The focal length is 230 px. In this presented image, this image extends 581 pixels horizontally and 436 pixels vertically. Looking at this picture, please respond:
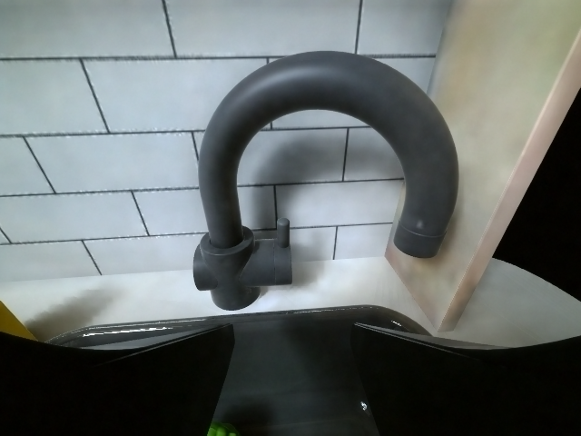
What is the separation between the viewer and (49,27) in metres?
0.112

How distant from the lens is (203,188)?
11.8 cm

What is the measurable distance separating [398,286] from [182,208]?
0.171 metres

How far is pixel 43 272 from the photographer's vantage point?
0.182 m

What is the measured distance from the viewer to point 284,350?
0.147 meters

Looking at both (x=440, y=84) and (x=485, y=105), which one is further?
(x=440, y=84)

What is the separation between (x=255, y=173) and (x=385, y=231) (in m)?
0.116

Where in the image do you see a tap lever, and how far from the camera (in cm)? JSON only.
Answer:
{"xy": [280, 248], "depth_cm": 14.7}

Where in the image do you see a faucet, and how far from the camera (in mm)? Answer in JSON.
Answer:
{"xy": [225, 275], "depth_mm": 139}

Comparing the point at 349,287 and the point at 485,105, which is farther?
the point at 349,287

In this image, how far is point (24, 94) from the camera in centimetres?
12.5

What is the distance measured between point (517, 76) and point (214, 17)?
0.137 metres

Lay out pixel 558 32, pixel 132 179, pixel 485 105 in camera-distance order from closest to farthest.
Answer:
pixel 558 32
pixel 485 105
pixel 132 179

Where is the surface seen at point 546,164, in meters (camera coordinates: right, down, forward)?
(0.980, -0.203, 0.863)

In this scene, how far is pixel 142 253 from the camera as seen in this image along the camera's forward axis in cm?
18.1

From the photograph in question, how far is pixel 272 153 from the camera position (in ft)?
0.492

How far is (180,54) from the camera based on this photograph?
121mm

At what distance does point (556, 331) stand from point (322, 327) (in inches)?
5.52

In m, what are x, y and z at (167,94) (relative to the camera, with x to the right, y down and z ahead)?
(-0.070, -0.071, 0.129)

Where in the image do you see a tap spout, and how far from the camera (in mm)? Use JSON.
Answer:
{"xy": [436, 171], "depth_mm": 88}
